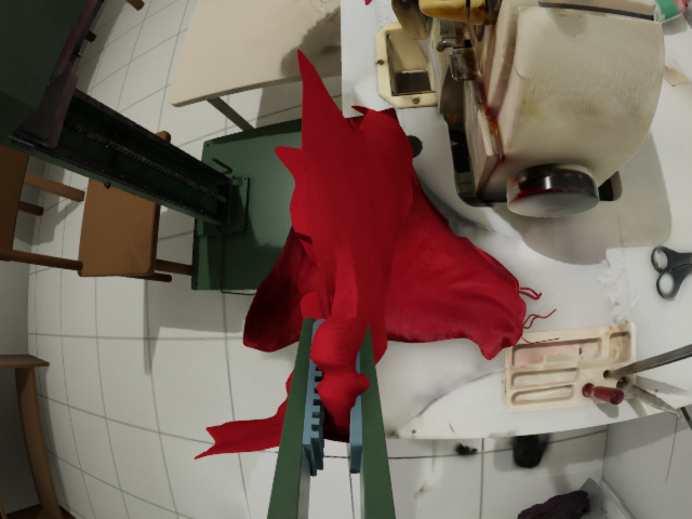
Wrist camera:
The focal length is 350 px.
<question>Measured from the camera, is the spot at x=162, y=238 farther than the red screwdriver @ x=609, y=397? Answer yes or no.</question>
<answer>Yes</answer>
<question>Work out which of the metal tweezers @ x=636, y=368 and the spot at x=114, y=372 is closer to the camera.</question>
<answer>The metal tweezers @ x=636, y=368 sits closer.</answer>
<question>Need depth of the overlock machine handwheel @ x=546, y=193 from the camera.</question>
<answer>Roughly 217 mm.</answer>
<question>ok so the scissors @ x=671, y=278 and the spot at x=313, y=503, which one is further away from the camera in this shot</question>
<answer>The spot at x=313, y=503 is the farther one.</answer>
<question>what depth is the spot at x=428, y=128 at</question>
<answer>It's roughly 338 mm from the lens.</answer>
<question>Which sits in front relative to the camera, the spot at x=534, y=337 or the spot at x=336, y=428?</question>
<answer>It's the spot at x=336, y=428.</answer>
